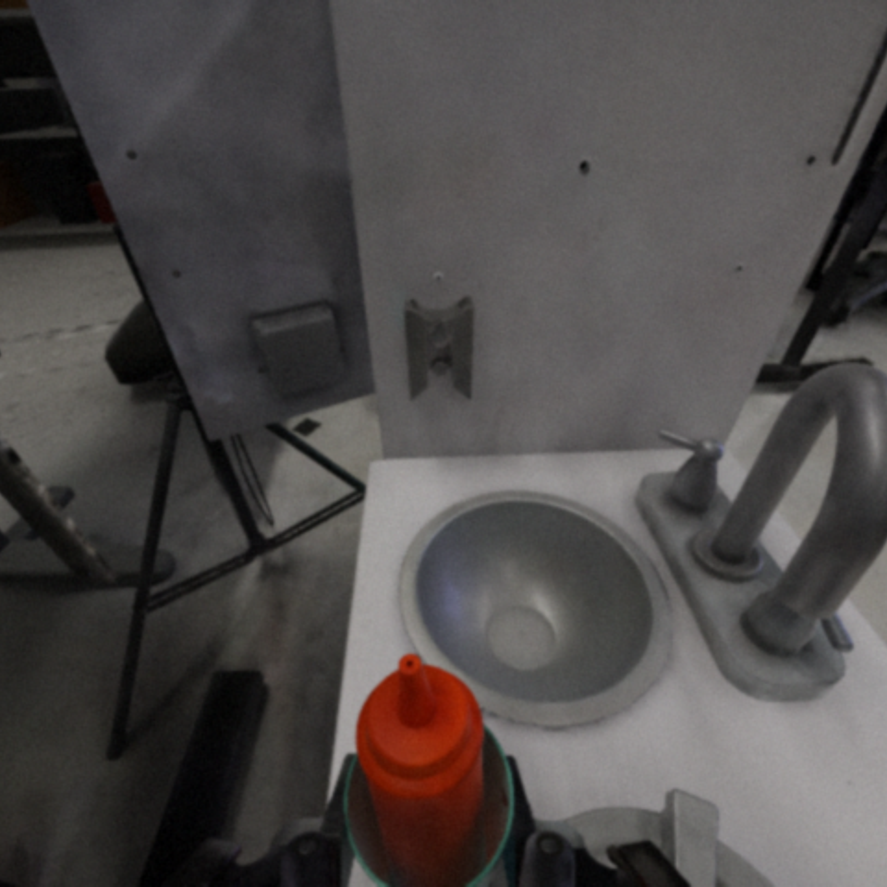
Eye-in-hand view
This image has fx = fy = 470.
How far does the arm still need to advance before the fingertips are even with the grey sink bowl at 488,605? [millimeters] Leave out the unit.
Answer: 189
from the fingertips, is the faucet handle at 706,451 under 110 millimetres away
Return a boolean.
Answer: false
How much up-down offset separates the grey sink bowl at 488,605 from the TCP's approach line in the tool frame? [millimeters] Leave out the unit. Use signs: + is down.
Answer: -5
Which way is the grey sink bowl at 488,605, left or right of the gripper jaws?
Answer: right
